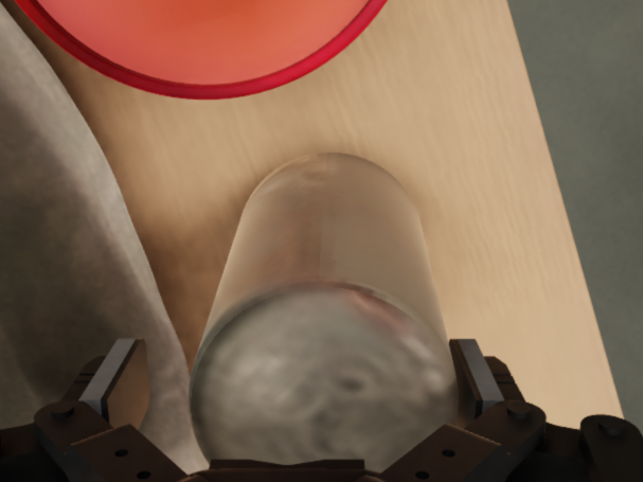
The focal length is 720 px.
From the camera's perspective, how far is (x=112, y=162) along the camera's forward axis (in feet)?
0.902

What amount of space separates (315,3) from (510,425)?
10.3cm

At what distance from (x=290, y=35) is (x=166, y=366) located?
147 millimetres

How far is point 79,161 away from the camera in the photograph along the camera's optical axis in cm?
25.1

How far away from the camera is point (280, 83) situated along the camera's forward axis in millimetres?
165

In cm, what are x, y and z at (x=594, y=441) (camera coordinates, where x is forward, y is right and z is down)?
(14.9, 5.6, 4.1)

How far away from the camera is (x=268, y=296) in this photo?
0.564 ft

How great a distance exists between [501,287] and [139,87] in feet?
0.577

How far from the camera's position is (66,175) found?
25.1 centimetres

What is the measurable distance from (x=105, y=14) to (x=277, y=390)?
0.097 metres

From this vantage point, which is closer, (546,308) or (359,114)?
(359,114)

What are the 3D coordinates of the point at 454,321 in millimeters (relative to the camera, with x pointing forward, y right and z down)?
(293, 54, 33)

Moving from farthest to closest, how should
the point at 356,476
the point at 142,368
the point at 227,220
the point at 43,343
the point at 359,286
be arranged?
the point at 227,220
the point at 43,343
the point at 142,368
the point at 359,286
the point at 356,476

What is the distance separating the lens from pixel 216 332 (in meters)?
0.175

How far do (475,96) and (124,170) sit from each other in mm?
135

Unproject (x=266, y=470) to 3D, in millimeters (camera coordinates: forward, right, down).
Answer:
(141, -11, 45)

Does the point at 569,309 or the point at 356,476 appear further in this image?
the point at 569,309

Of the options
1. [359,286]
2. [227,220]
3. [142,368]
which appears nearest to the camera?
[359,286]

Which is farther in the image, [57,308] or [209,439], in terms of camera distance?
[57,308]

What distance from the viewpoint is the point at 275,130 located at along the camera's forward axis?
0.271 meters

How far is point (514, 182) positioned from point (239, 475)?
177 millimetres

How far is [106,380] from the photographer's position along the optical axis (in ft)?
0.576

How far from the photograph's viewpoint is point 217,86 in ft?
0.544
